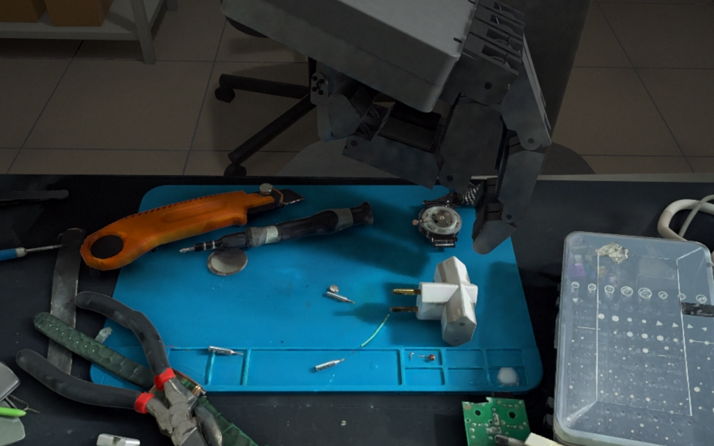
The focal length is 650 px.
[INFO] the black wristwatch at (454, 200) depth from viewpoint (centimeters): 53.2
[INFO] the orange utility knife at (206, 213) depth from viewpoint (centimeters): 49.7
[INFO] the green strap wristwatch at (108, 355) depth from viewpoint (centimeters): 41.7
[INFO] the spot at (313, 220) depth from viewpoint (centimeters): 49.2
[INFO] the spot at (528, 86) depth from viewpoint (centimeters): 37.4
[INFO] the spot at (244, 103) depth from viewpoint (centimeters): 190.1
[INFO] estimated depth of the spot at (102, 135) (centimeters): 178.0
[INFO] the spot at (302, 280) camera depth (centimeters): 47.2
